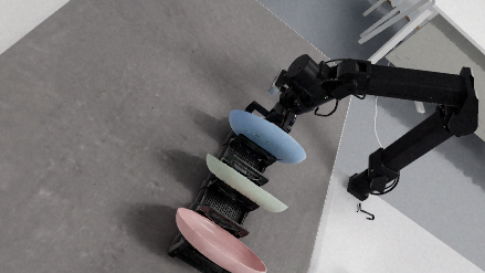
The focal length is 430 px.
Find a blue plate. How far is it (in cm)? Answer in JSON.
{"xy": [284, 153], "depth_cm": 91.7}
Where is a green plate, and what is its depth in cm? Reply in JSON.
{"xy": [213, 165], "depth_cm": 82.7}
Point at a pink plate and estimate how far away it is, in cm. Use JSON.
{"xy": [206, 242], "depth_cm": 69.7}
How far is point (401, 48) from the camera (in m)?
2.674
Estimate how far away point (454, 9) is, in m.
2.446
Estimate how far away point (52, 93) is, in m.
0.840
